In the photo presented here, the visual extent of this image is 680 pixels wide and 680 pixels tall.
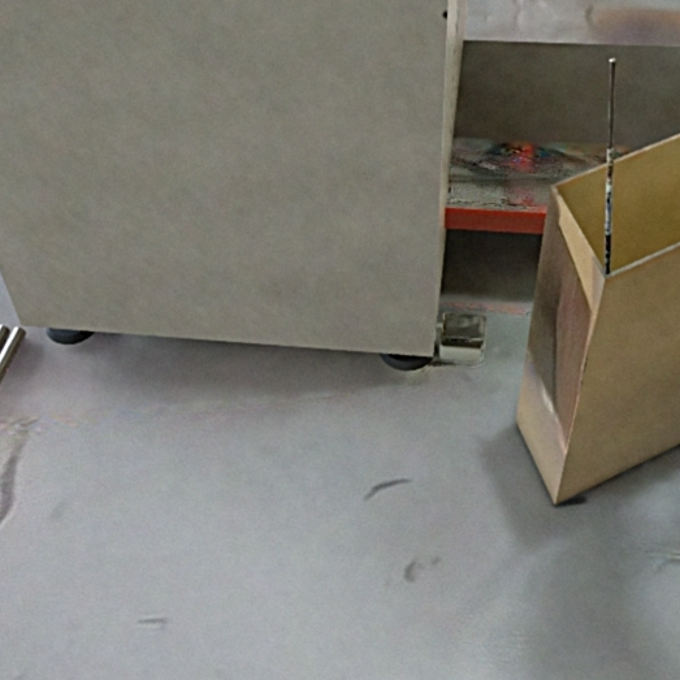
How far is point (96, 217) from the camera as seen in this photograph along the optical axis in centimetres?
144.2

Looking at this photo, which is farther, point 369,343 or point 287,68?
point 369,343

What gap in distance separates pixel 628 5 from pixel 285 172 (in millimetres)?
1063

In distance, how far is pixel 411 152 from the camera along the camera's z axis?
129.7 centimetres

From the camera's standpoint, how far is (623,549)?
4.685 ft

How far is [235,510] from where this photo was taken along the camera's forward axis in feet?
4.873

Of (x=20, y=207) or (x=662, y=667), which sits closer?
(x=662, y=667)

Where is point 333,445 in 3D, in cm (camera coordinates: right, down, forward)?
(-1.0, 14.6, 154.4)

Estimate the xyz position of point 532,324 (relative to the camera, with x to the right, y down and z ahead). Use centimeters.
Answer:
(23.3, -1.8, 138.6)

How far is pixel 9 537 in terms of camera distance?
1472 millimetres

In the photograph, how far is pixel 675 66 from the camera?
1.742m

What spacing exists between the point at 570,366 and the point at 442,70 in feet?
1.175

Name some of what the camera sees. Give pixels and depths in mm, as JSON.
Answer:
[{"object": "open carton", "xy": [607, 379], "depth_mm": 1287}]

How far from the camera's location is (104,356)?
1658mm

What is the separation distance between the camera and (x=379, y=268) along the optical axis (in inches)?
56.96

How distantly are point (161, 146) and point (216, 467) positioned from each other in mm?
449

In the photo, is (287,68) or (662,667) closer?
(287,68)

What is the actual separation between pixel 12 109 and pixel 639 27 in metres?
1.229
